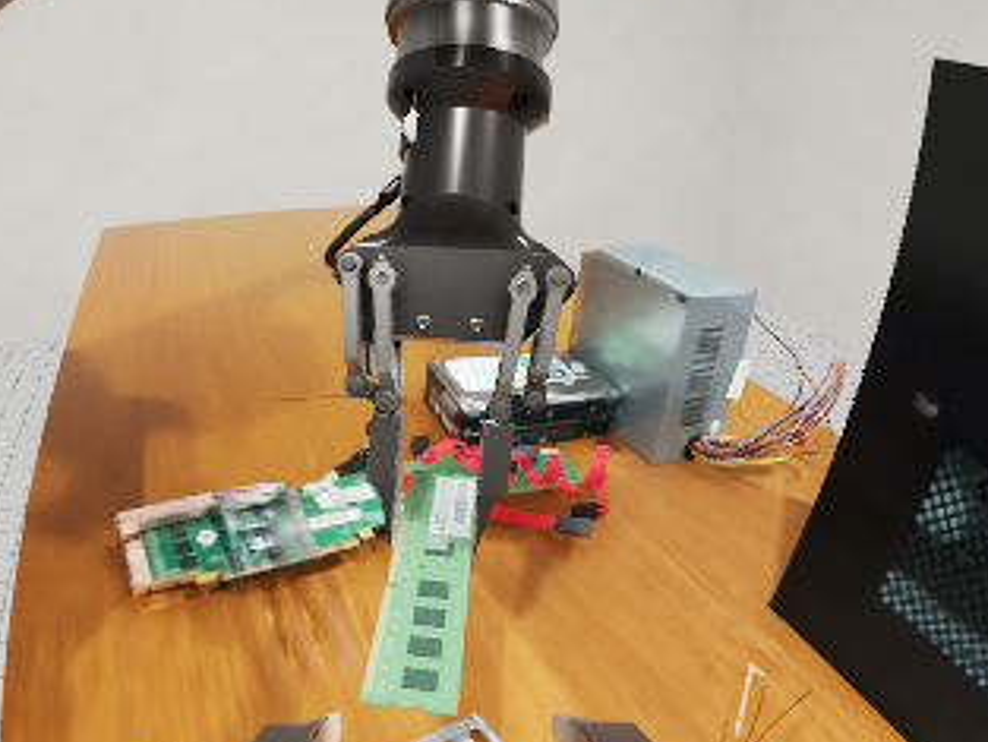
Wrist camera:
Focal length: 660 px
Operator: Would you say the green graphics card at pixel (235, 525) is left or right of the gripper?
Robot: Should be left.
Operator: What's the approach-axis offset to the grey power supply at pixel (626, 307) from the fingertips, in centimetres?
Robot: Looks like 35.4 centimeters.
Operator: Relative to the gripper's current aim, how far over and up or down is the grey power supply at pixel (626, 307), in centimetres?
Robot: Slide 16.2 centimeters to the right and 22.4 centimeters up.
Operator: How far apart sideways are the gripper tips and the green memory stick at pixel (411, 623), and in what direction, in centimetres?
Robot: That's 1.1 centimeters to the left.
Operator: how far should the hand go to the side and up or down to be in front of the red sata cable at pixel (591, 478)
In centimetres, please.
Robot: Move the gripper 11.2 centimeters to the right and 7.8 centimeters up.
Operator: How far across, left or right, is the surface at (162, 522) from the jaws, in centimetres?
Robot: 17.3 centimeters to the left, roughly.
